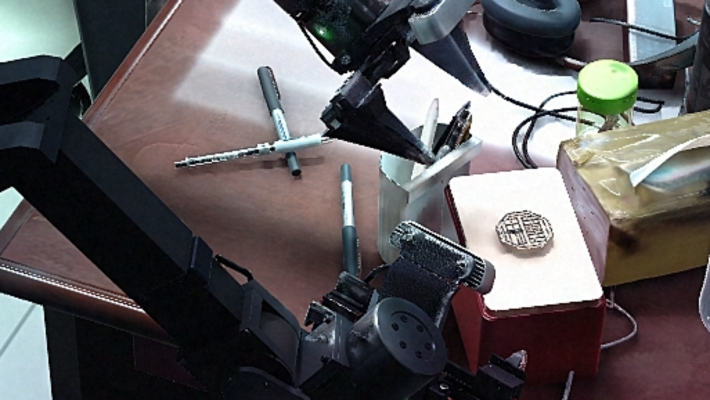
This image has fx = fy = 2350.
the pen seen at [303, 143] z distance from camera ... 1.98 m.
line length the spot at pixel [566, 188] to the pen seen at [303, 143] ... 0.23 m.
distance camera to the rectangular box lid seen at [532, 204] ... 1.83 m.
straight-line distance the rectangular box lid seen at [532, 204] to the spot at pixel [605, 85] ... 0.17 m.
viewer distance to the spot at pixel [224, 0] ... 2.15 m.
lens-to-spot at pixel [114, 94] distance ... 2.05 m.
